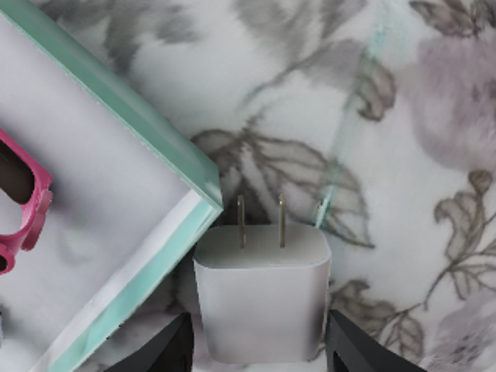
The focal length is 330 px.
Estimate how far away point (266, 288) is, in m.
0.097
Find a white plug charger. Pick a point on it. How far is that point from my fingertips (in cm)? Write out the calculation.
Where the fingertips would meet: at (259, 325), depth ≈ 11.2 cm
White plug charger: at (248, 282), depth ≈ 9.6 cm
Forward = object depth − fingertip depth = 9.6 − 11.2 = -1.6 cm
Right of the fingertips ≈ -0.5 cm
Down from the fingertips ≈ -1.9 cm
Straight-line distance = √(forward² + right² + down²) = √((-1.6)² + (-0.5)² + (-1.9)²) = 2.5 cm
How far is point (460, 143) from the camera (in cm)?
10.3
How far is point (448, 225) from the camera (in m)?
0.118
